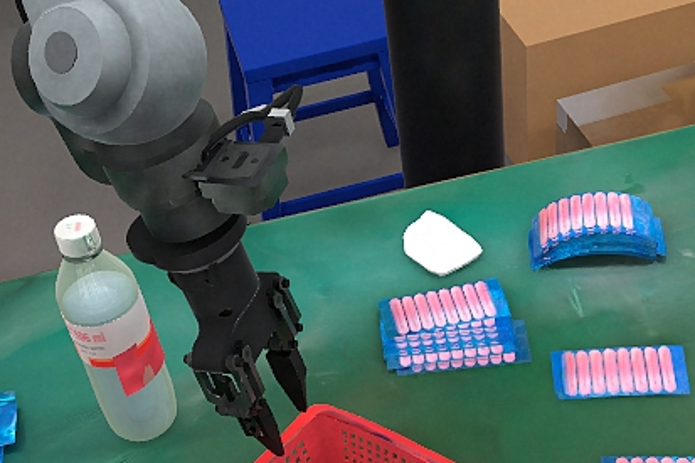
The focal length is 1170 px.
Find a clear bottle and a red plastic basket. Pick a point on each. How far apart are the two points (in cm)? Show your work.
Clear bottle: at (122, 320), depth ≈ 93.5 cm
Red plastic basket: at (323, 450), depth ≈ 97.6 cm
Offset across the image ≈ 19.3 cm
Depth offset = 97.6 - 93.5 = 4.1 cm
Distance = √(offset across the image² + depth offset²) = √(19.3² + 4.1²) = 19.7 cm
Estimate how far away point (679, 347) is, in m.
1.03
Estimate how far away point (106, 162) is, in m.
0.69
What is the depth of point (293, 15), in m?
2.13
